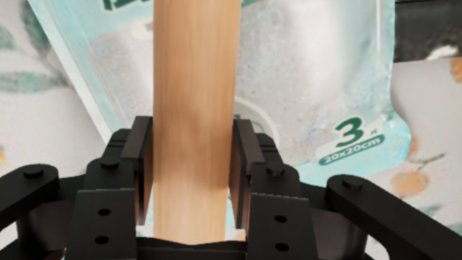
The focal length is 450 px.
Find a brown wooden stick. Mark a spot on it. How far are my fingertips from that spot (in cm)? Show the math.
Where the fingertips would meet: at (192, 150), depth ~ 15.6 cm
Brown wooden stick: at (206, 93), depth ~ 13.4 cm
Ahead = object depth - fingertip depth = 13.4 - 15.6 = -2.2 cm
Right of the fingertips ~ 0.4 cm
Down from the fingertips ~ -1.8 cm
Straight-line distance = sqrt(ahead**2 + right**2 + down**2) = sqrt((-2.2)**2 + 0.4**2 + (-1.8)**2) = 2.9 cm
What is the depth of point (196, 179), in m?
0.145
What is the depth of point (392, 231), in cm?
9.2
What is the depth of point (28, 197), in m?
0.103
